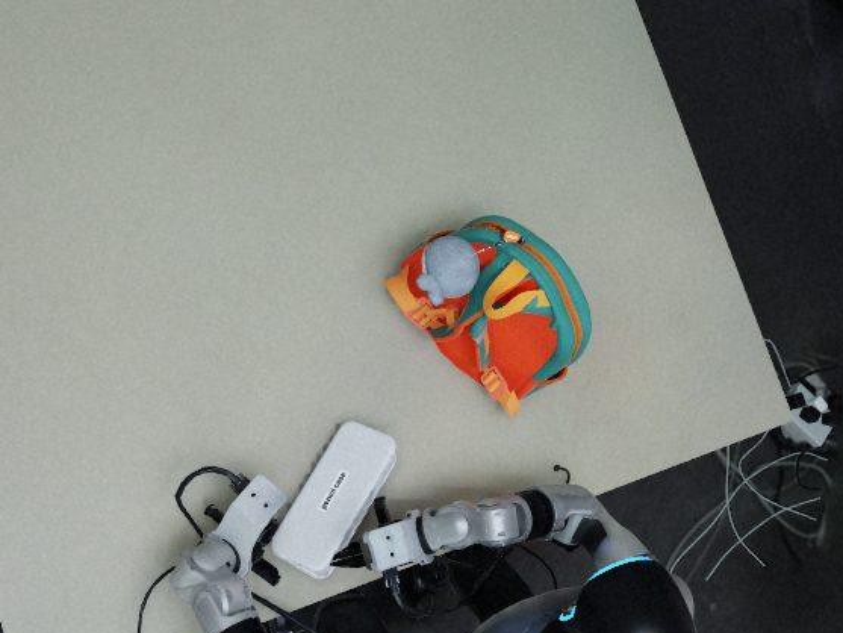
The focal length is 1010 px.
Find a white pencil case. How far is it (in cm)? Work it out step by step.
Position in the image: (332, 495)
Edges: (295, 566), (376, 430)
Size in pixels = √((376 - 295)² + (566 - 430)²) = 158 px
Physical size ≈ 20.5 cm
Distance from the camera = focal length · physical size / size in pixels = 1010 · 20.5 / 158 = 131.0 cm
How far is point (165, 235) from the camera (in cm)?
136.9
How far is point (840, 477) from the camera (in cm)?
260.4
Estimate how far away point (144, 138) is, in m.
1.387
